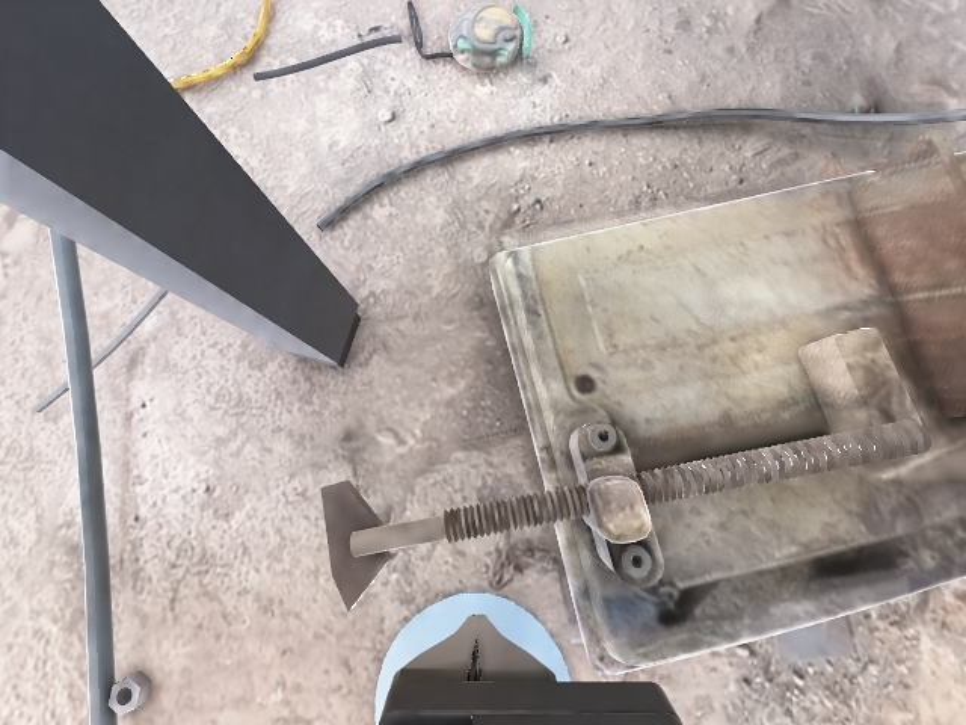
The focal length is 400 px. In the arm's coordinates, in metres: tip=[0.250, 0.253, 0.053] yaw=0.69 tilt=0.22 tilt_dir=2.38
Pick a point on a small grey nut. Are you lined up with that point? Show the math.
Small grey nut: at (119, 689)
Going straight down, the gripper lands at: (483, 574)
Gap right in the picture ≈ -0.214 m
Gap up in the picture ≈ -0.062 m
Picture right, in the arm's axes = (cos(yaw), sin(yaw)) = (cos(0.69), sin(0.69)) = (0.771, 0.637)
Picture up, in the arm's axes = (-sin(yaw), cos(yaw)) = (-0.637, 0.771)
Move = gap right · picture right + gap up · picture up = -0.214 · (0.771, 0.637) + (-0.062) · (-0.637, 0.771) = (-0.126, -0.184) m
Goal = tip + move = (0.250, 0.253) + (-0.126, -0.184) = (0.124, 0.069) m
Length of the move = √((-0.126)² + (-0.184)²) = 0.223 m
Lined up (within 0.02 m)? 0.223 ≥ 0.02, so no
